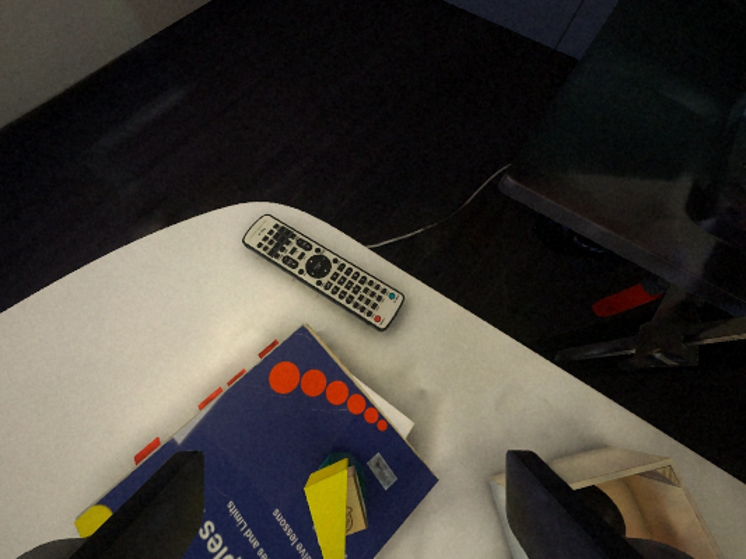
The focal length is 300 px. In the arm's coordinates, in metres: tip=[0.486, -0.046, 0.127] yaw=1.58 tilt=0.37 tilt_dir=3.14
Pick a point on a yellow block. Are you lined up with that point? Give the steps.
Yellow block: pixel (328, 506)
Spot straight below the gripper: (354, 417)
Offset right in the image: about -0.013 m
Offset up in the image: about -0.037 m
Image right, in the arm's axes = (cos(yaw), sin(yaw)) = (cos(1.58), sin(1.58)) = (-0.009, 1.000)
Image up, in the arm's axes = (-sin(yaw), cos(yaw)) = (-1.000, -0.009)
Move = offset right * image right + offset up * image up = -0.013 * (-0.009, 1.000) + (-0.037) * (-1.000, -0.009) = (0.037, -0.013) m
New position = tip + move = (0.486, -0.046) + (0.037, -0.013) = (0.523, -0.059) m
Distance to move = sqrt(0.037^2 + (-0.013)^2) = 0.039 m
Lined up (within 0.02 m)? 0.039 >= 0.02, so no
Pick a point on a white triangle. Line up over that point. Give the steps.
White triangle: pixel (389, 409)
Spot straight below the gripper: (354, 417)
Offset right in the image: about 0.033 m
Offset up in the image: about 0.007 m
Image right, in the arm's axes = (cos(yaw), sin(yaw)) = (cos(1.58), sin(1.58)) = (-0.009, 1.000)
Image up, in the arm's axes = (-sin(yaw), cos(yaw)) = (-1.000, -0.009)
Move = offset right * image right + offset up * image up = 0.033 * (-0.009, 1.000) + 0.007 * (-1.000, -0.009) = (-0.007, 0.033) m
New position = tip + move = (0.486, -0.046) + (-0.007, 0.033) = (0.479, -0.013) m
Distance to move = sqrt((-0.007)^2 + 0.033^2) = 0.034 m
Already lined up (within 0.02 m)? 0.034 >= 0.02, so no
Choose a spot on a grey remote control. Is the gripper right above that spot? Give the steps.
Grey remote control: pixel (378, 310)
Spot straight below the gripper: (354, 417)
Offset right in the image: about 0.027 m
Offset up in the image: about 0.107 m
Image right, in the arm's axes = (cos(yaw), sin(yaw)) = (cos(1.58), sin(1.58)) = (-0.009, 1.000)
Image up, in the arm's axes = (-sin(yaw), cos(yaw)) = (-1.000, -0.009)
Move = offset right * image right + offset up * image up = 0.027 * (-0.009, 1.000) + 0.107 * (-1.000, -0.009) = (-0.107, 0.026) m
New position = tip + move = (0.486, -0.046) + (-0.107, 0.026) = (0.379, -0.020) m
Distance to move = sqrt((-0.107)^2 + 0.026^2) = 0.110 m
Lined up (within 0.02 m)? 0.110 >= 0.02, so no
